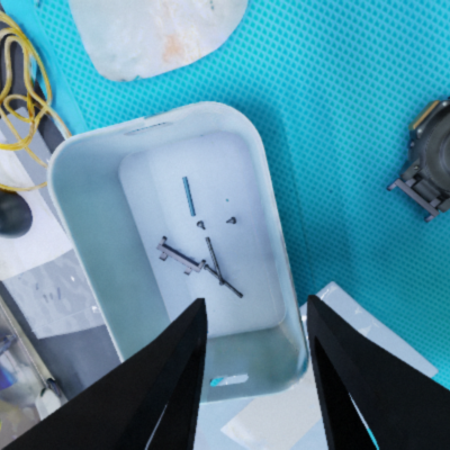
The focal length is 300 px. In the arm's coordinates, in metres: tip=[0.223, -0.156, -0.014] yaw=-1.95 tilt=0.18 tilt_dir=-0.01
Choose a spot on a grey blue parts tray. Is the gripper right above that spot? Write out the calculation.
Grey blue parts tray: at (123, 181)
Where the gripper would land: (261, 255)
Error right in the image ≈ -0.072 m
Error up in the image ≈ 0.042 m
Image right, in the arm's axes = (cos(yaw), sin(yaw)) = (cos(-1.95), sin(-1.95)) = (-0.370, -0.929)
Image up, in the arm's axes = (-sin(yaw), cos(yaw)) = (0.929, -0.370)
Move = error right × image right + error up × image up = -0.072 × (-0.370, -0.929) + 0.042 × (0.929, -0.370) = (0.066, 0.051) m
New position = tip + move = (0.223, -0.156) + (0.066, 0.051) = (0.289, -0.105) m
Length of the move = √(0.066² + 0.051²) = 0.083 m
Lined up (within 0.02 m)? 0.083 ≥ 0.02, so no
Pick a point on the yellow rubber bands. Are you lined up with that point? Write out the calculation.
Yellow rubber bands: at (27, 46)
Where the gripper would land: (261, 255)
Error right in the image ≈ -0.107 m
Error up in the image ≈ 0.107 m
Image right, in the arm's axes = (cos(yaw), sin(yaw)) = (cos(-1.95), sin(-1.95)) = (-0.370, -0.929)
Image up, in the arm's axes = (-sin(yaw), cos(yaw)) = (0.929, -0.370)
Move = error right × image right + error up × image up = -0.107 × (-0.370, -0.929) + 0.107 × (0.929, -0.370) = (0.139, 0.060) m
New position = tip + move = (0.223, -0.156) + (0.139, 0.060) = (0.362, -0.096) m
Length of the move = √(0.139² + 0.060²) = 0.151 m
Lined up (within 0.02 m)? 0.151 ≥ 0.02, so no
